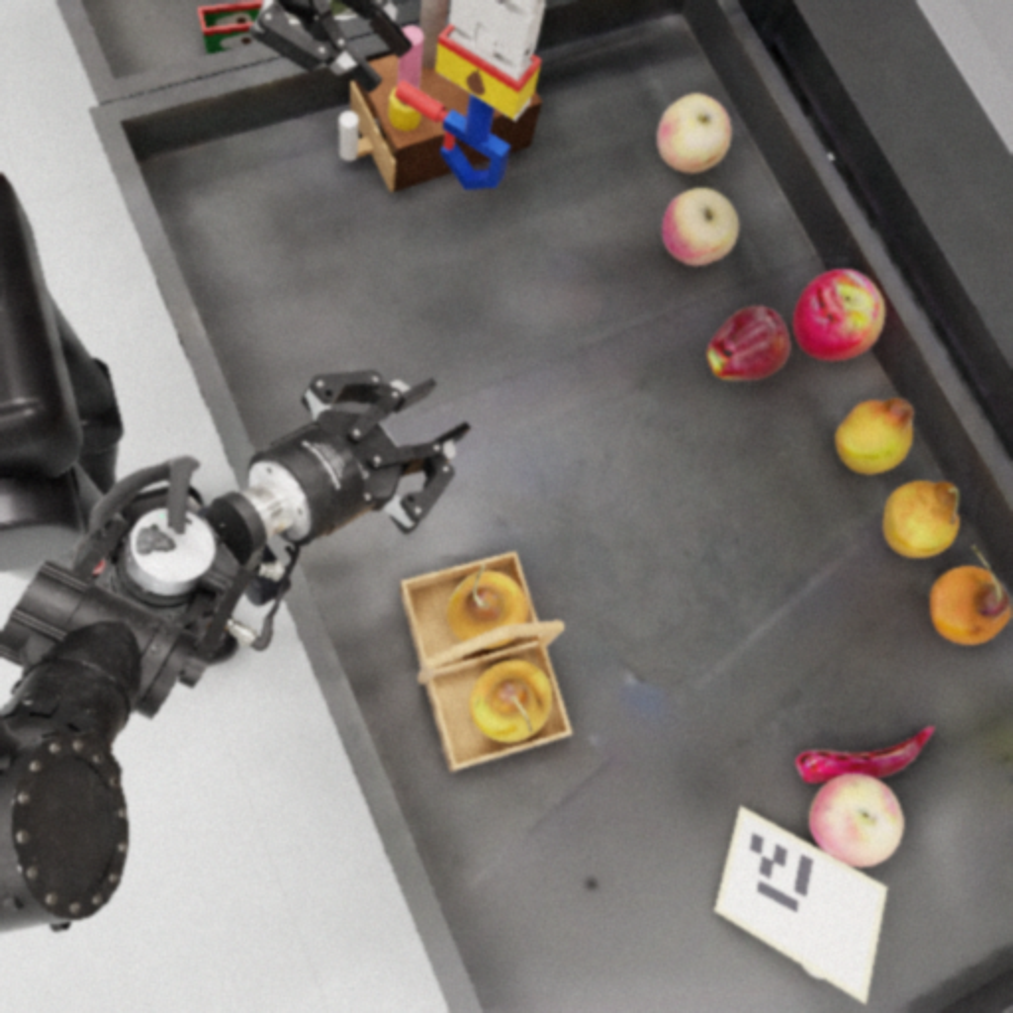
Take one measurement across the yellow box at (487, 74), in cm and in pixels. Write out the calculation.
Real size ≈ 8.0 cm
Endpoints: (437, 55), (533, 91)
Size in the image = √((533 − 437)² + (91 − 55)²) = 103 px
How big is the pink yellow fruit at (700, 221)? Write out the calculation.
Real size ≈ 8.0 cm
Endpoints: (700, 188), (700, 264)
Size in the image = 264 − 188 = 76 px
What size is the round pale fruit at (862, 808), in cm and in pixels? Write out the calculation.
Real size ≈ 8.3 cm
Endpoints: (837, 860), (877, 779)
Size in the image = √((877 − 837)² + (860 − 779)²) = 90 px
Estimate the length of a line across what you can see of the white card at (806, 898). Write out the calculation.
Real size ≈ 9.7 cm
Endpoints: (778, 949), (830, 855)
Size in the image = √((830 − 778)² + (949 − 855)²) = 107 px
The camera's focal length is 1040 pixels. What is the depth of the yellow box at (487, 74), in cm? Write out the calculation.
Depth = focal length × real size ÷ size in the image = 1040 × 8.0 ÷ 103 = 80.8 cm
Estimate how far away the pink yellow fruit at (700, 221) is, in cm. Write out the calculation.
Depth = focal length × real size ÷ size in the image = 1040 × 8.0 ÷ 76 = 109.5 cm
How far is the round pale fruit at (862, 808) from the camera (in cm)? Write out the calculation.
Depth = focal length × real size ÷ size in the image = 1040 × 8.3 ÷ 90 = 95.9 cm
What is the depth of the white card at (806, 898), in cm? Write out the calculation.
Depth = focal length × real size ÷ size in the image = 1040 × 9.7 ÷ 107 = 94.3 cm
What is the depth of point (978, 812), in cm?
103.6
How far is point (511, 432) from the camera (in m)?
1.087
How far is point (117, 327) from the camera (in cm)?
190.4
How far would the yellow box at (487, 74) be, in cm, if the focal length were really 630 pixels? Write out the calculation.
Depth = focal length × real size ÷ size in the image = 630 × 8.0 ÷ 103 = 48.9 cm
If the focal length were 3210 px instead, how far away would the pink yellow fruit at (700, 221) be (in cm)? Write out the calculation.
Depth = focal length × real size ÷ size in the image = 3210 × 8.0 ÷ 76 = 337.9 cm
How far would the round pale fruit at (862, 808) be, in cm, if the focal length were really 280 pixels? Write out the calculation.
Depth = focal length × real size ÷ size in the image = 280 × 8.3 ÷ 90 = 25.8 cm
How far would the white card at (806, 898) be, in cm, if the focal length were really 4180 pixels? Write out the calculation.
Depth = focal length × real size ÷ size in the image = 4180 × 9.7 ÷ 107 = 378.9 cm
